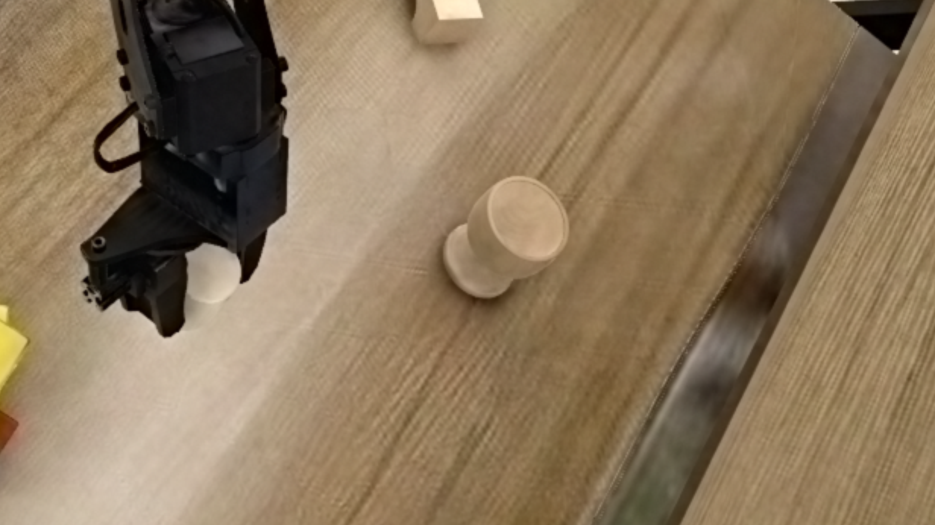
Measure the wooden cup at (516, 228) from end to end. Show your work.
Real size: about 7.1 cm
Edges: (459, 286), (553, 192)
Size in pixels = sqrt((553 - 459)^2 + (286 - 192)^2) = 133 px
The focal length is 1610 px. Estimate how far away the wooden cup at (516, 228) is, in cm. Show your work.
Depth = focal length * real size / size in pixels = 1610 * 7.1 / 133 = 85.9 cm
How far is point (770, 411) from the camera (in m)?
0.731
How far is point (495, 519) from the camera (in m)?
0.808
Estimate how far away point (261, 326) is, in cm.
80.7
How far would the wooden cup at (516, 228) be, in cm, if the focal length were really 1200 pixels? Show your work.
Depth = focal length * real size / size in pixels = 1200 * 7.1 / 133 = 64.1 cm
